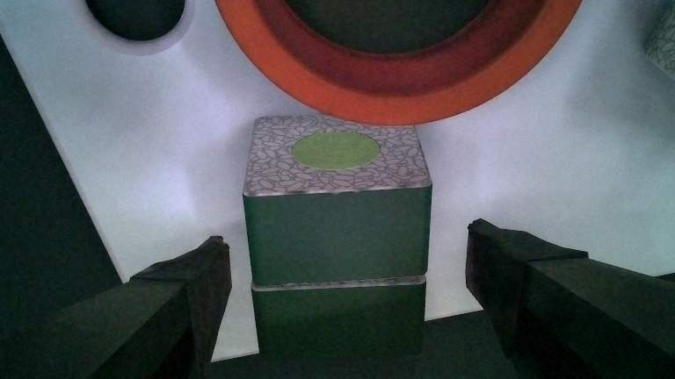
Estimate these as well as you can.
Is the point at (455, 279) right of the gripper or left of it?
right

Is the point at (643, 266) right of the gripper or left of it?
right

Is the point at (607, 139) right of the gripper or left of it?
right

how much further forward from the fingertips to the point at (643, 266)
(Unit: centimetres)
2.3

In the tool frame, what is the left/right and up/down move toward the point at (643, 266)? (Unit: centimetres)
right by 8.5, down by 2.6

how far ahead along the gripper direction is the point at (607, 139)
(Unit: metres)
0.023

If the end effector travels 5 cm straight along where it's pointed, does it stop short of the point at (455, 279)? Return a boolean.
false

